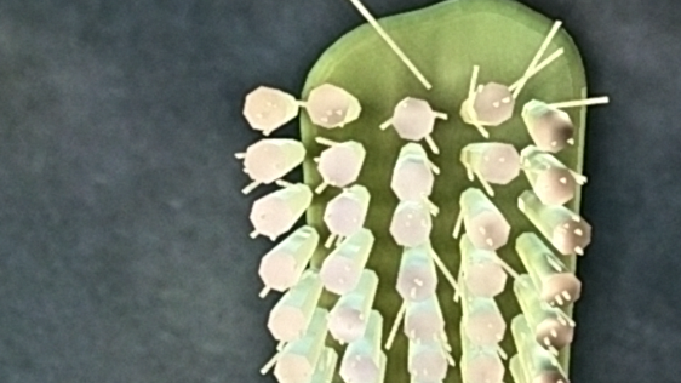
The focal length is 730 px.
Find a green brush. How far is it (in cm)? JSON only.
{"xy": [473, 252], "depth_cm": 7.6}
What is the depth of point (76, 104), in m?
0.090
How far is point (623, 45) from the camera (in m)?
0.088
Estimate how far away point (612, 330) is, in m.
0.097
